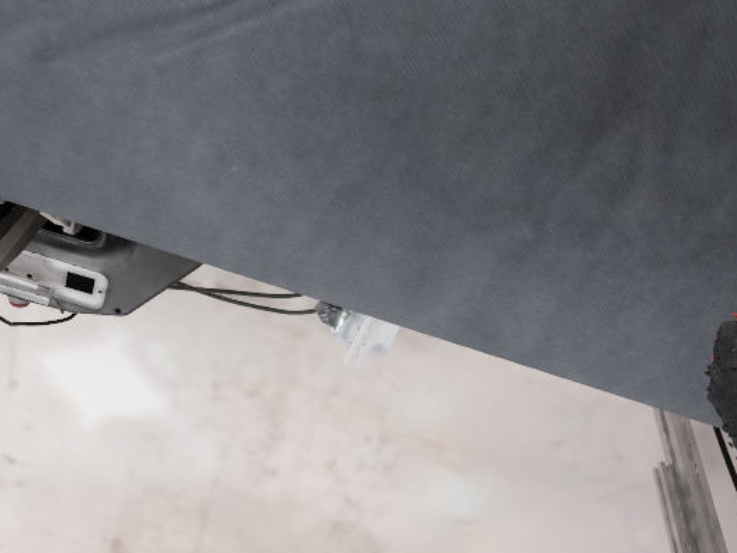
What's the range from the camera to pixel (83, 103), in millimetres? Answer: The depth is 238 millimetres.
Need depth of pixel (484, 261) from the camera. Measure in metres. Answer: Depth: 0.267 metres.
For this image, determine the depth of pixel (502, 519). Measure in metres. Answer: I'd say 1.928 metres.
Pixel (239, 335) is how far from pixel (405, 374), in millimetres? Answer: Around 320 millimetres, point to point.
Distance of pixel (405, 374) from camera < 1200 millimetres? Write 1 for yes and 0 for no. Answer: 0
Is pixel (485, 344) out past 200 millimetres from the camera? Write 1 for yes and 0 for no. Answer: 1
